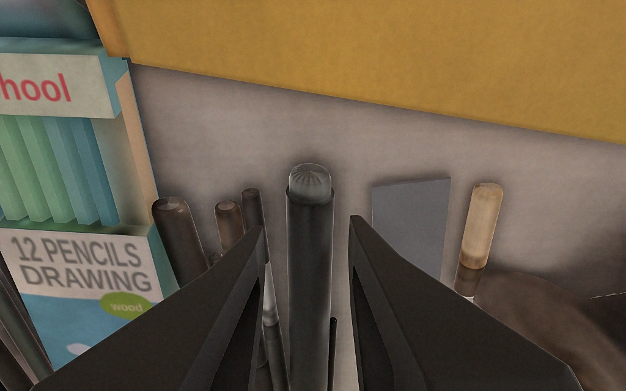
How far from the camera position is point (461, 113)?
0.118 metres

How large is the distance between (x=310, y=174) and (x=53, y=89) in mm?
70

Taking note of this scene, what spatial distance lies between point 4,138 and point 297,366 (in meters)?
0.131

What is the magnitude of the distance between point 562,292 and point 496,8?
0.108 meters

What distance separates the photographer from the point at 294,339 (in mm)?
177

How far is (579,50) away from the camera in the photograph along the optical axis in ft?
0.355

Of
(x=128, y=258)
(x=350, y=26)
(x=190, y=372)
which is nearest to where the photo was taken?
(x=190, y=372)

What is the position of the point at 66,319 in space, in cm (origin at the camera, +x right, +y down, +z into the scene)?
(-8.8, 4.4, 16.4)

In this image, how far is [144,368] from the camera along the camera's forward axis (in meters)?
0.061

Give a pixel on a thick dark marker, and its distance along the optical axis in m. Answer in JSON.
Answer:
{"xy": [308, 258], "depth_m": 0.148}

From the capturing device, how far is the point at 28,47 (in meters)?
0.111

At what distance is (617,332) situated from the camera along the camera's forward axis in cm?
14.8

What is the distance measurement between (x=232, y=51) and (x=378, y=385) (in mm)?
85

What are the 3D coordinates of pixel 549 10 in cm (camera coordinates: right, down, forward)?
(5.3, -4.2, 10.3)

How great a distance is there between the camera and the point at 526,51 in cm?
10.8

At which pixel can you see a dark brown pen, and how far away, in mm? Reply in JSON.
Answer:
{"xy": [167, 213], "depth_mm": 143}

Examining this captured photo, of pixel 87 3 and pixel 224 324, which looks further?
pixel 87 3

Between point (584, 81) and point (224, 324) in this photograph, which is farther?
point (584, 81)

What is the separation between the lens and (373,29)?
10.6 centimetres

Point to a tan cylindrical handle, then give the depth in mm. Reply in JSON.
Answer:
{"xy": [475, 249], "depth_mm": 155}
